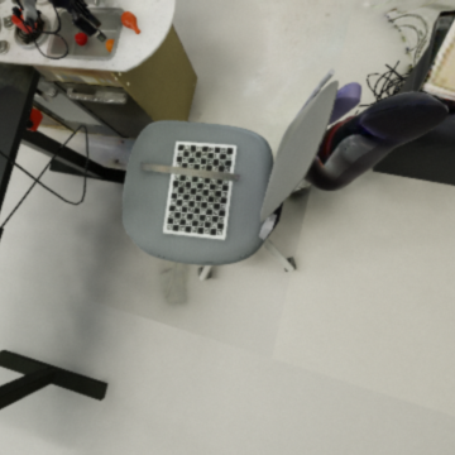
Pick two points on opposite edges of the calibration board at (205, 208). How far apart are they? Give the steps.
Actual size ≈ 19.9 cm
Edge pixels: (166, 203), (228, 211)
Size in pixels = √((228 − 166)² + (211 − 203)²) = 63 px
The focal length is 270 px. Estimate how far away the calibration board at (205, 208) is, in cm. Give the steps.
Distance from the camera = focal length × actual size ÷ size in pixels = 270 × 19.9 ÷ 63 = 85.3 cm
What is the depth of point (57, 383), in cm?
129.3
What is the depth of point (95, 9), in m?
0.893
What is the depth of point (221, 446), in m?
1.181
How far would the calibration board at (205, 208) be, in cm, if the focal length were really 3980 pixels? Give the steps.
Distance from the camera = focal length × actual size ÷ size in pixels = 3980 × 19.9 ÷ 63 = 1257.2 cm
